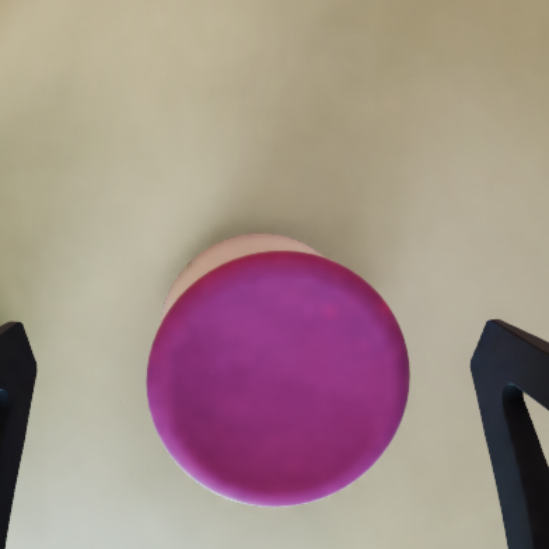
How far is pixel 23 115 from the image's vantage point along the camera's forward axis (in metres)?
0.165

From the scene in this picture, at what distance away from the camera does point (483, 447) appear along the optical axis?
0.600 ft

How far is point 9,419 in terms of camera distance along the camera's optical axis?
76mm

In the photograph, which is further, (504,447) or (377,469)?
(377,469)

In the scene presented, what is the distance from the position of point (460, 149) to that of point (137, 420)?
17.4 cm

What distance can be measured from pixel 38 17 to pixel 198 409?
186 mm

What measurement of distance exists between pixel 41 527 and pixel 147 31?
224mm

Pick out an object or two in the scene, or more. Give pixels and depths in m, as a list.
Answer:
- purple plastic cup (251, 366): 0.089 m

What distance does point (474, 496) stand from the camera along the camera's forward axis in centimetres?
18.3

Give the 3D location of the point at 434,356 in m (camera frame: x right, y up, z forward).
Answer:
(0.067, -0.033, 0.180)

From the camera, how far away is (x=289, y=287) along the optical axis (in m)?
0.090

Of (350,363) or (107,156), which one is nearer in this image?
(350,363)

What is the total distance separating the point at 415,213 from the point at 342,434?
0.373 feet

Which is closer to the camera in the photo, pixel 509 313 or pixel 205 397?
pixel 205 397

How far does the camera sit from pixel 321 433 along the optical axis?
9.1 cm

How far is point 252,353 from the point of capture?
0.089 m

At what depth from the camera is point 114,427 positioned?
0.169 metres

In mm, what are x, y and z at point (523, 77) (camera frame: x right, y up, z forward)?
(121, 93, 185)
